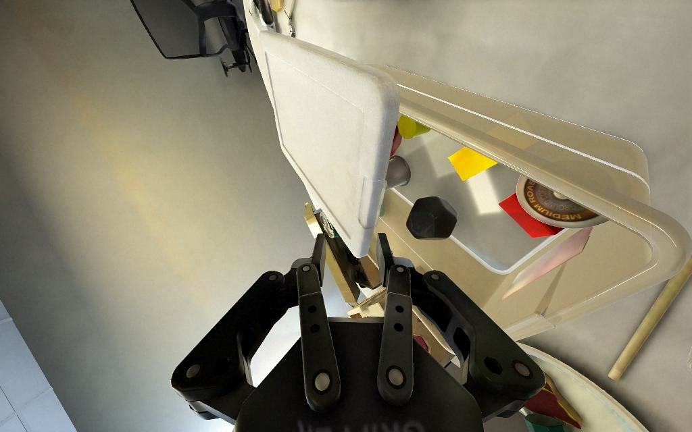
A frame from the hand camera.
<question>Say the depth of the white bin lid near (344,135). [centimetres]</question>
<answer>18.8 cm</answer>
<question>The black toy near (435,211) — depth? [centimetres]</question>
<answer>23.8 cm</answer>
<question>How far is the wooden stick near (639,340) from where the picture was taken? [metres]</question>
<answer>0.159 m</answer>
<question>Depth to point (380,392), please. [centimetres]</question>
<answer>6.9 cm</answer>
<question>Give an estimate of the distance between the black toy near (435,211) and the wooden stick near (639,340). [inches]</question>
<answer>7.2 in</answer>
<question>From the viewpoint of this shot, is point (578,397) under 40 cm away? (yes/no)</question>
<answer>Yes</answer>
